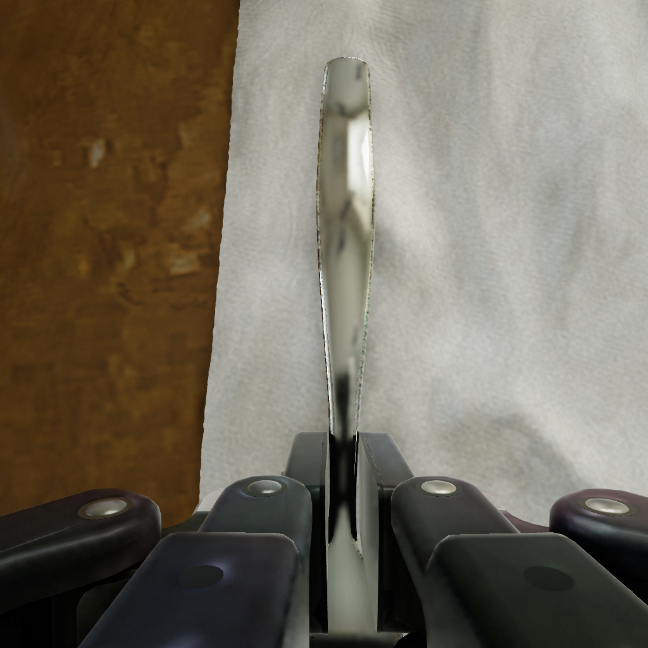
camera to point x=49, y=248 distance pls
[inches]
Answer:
6.6 inches, roughly.
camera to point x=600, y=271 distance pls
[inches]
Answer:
6.2 inches, roughly.
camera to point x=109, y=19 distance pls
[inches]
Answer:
7.4 inches, roughly.
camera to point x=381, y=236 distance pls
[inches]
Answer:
6.1 inches, roughly.
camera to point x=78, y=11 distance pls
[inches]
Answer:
7.4 inches, roughly.
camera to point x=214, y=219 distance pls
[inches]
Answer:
6.6 inches, roughly.
